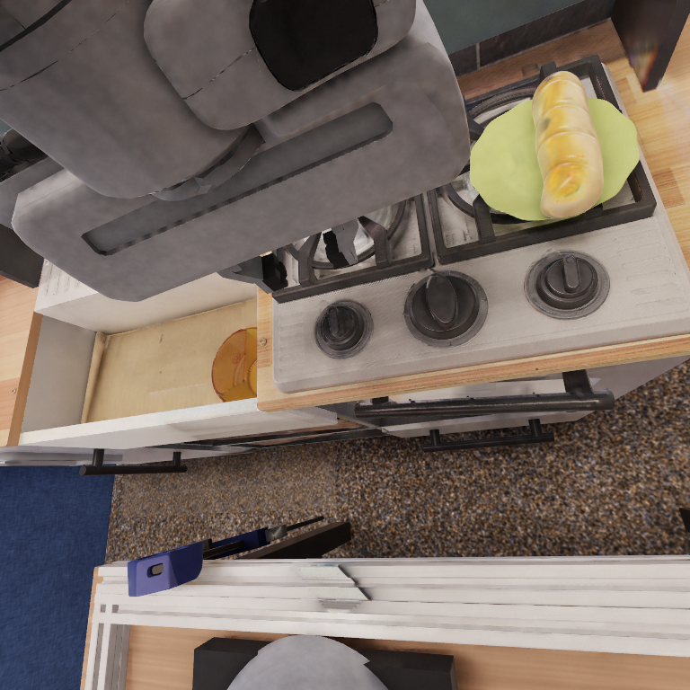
[INFO] farther of the bread at pixel (561, 137) and the oven door at pixel (536, 420): The oven door.
[INFO] the stove knob at pixel (336, 326) depth: 283 mm.
[INFO] depth to the surface at (25, 382): 455 mm.
[INFO] the surface at (628, 667) depth: 204 mm.
[INFO] depth to the surface at (39, 188): 155 mm.
[INFO] farther item, the surface at (425, 645) vs the surface at (192, 81): The surface at (425, 645).
